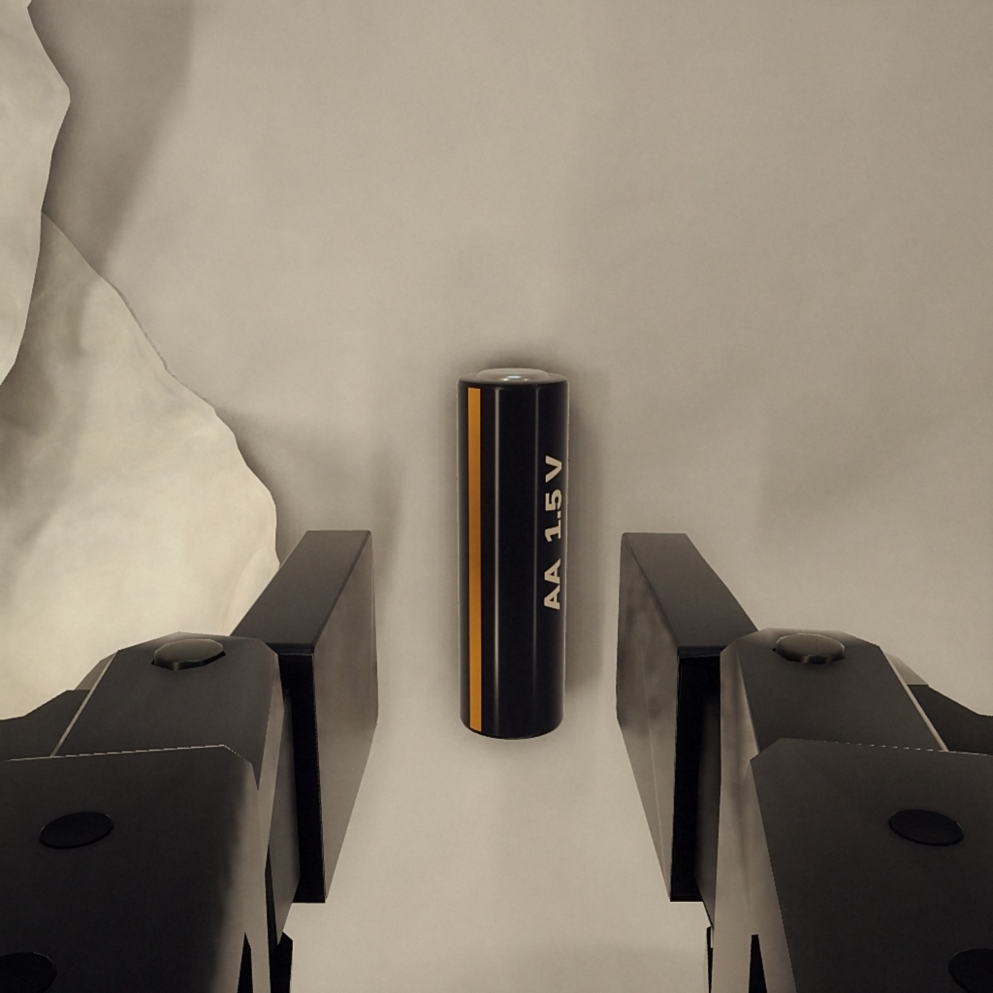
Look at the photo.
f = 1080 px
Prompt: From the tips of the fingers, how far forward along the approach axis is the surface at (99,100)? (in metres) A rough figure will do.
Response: 0.04 m

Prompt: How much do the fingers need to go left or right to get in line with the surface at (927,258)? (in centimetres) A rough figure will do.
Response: Right 6 cm

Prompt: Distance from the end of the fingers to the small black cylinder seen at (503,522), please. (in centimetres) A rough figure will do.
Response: 2 cm

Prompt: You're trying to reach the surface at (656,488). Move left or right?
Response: Right

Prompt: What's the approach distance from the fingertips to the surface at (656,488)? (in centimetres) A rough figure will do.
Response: 4 cm

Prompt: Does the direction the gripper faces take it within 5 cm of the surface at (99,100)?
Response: No

